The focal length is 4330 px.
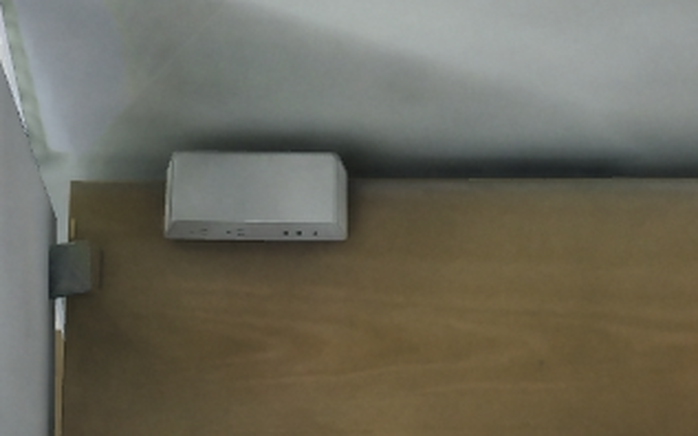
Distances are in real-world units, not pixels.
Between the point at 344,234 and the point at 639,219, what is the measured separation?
0.310 meters

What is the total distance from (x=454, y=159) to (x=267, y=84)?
0.874 ft

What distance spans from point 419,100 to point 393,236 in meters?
0.167

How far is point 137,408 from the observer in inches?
175.61

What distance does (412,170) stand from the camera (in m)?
4.605

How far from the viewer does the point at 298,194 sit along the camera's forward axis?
4491 mm

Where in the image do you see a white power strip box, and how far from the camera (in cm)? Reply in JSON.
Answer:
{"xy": [205, 203], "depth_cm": 448.9}

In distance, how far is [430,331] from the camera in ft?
14.725

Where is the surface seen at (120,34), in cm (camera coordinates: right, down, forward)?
(-22.8, -18.3, 430.8)

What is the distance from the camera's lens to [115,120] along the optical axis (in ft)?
14.736

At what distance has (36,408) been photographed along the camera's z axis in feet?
14.377

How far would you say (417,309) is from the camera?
4.498 meters

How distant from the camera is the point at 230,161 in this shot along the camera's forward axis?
450.7 cm

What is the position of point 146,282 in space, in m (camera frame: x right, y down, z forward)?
(-0.211, 0.068, 4.517)

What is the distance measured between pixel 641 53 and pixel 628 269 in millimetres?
274
